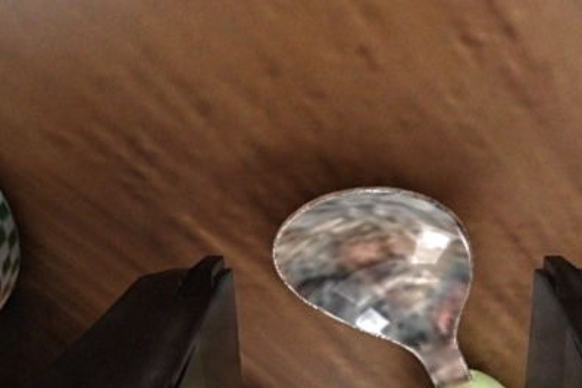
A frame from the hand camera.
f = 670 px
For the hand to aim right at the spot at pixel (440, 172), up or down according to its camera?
up

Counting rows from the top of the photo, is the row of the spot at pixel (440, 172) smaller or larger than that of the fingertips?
smaller

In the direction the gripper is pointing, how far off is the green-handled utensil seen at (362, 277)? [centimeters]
approx. 2 cm

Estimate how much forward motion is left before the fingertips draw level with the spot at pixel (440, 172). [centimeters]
approx. 2 cm

